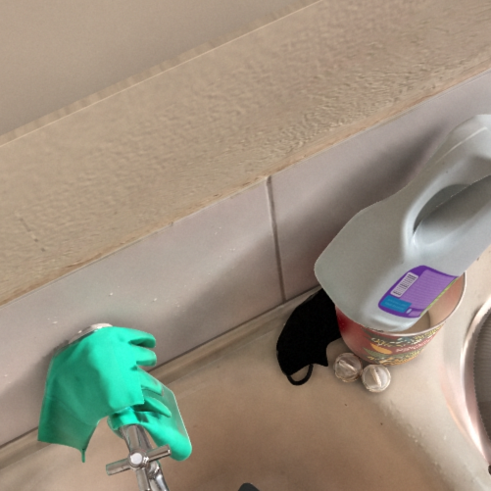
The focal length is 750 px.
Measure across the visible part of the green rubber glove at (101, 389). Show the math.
Physical size ≈ 16.4 cm
Endpoints: (39, 422), (156, 360)
Apparent size = √((156 - 39)² + (422 - 360)²) = 132 px
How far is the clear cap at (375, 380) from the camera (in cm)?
95.7
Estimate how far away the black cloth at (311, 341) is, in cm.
100.4
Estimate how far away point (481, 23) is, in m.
0.723
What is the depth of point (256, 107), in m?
0.667
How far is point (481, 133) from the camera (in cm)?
76.4
